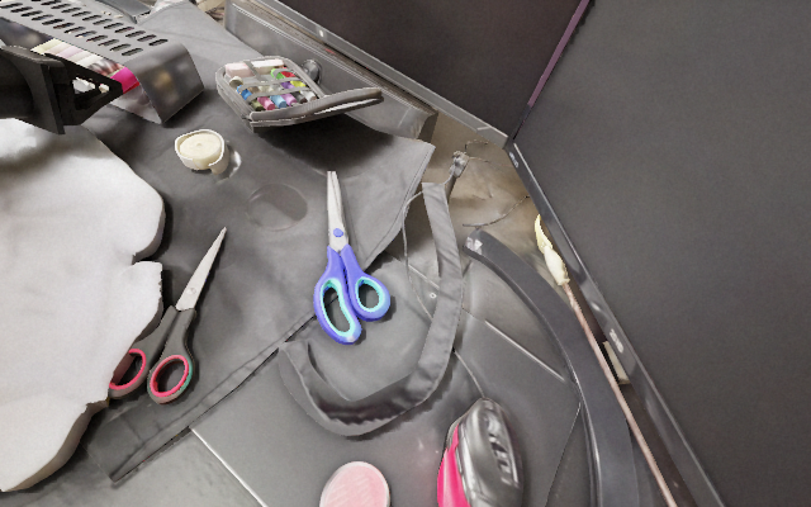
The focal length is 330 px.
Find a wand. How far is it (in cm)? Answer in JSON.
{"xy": [560, 275], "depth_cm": 41.6}
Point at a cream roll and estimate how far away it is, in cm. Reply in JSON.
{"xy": [203, 154], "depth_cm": 39.1}
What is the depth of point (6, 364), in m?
0.26
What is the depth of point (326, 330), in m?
0.33
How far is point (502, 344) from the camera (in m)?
0.37
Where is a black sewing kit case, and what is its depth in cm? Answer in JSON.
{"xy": [231, 98], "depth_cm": 44.7}
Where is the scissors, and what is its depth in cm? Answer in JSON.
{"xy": [172, 339], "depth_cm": 29.8}
